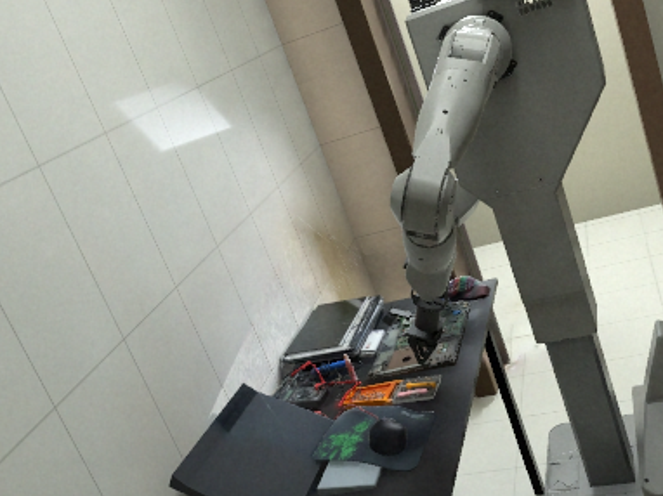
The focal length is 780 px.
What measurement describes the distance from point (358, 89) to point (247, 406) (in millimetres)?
1410

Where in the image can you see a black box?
(275, 479)

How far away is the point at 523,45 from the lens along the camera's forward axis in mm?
1696

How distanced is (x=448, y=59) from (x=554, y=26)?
0.307 meters

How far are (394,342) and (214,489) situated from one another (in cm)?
76.5

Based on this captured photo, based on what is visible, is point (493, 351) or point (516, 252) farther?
point (493, 351)

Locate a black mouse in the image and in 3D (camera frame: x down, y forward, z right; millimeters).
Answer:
(380, 434), at (413, 1736, 110)

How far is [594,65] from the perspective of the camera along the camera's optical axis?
5.475ft

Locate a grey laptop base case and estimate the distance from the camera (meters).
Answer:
(380,370), 2.095 meters

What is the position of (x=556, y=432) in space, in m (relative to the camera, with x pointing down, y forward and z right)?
(0.573, 2.415, 0.697)

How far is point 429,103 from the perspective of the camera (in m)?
1.424

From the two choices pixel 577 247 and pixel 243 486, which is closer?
pixel 243 486

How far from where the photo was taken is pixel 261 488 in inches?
65.76

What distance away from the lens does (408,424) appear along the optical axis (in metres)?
1.807

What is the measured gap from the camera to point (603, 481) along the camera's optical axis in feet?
6.973

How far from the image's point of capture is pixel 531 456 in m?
2.518

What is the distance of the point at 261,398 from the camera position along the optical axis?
1.907 meters

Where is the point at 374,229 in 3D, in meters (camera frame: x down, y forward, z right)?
(-0.072, 3.065, 0.168)

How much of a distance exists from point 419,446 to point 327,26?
1.649 m
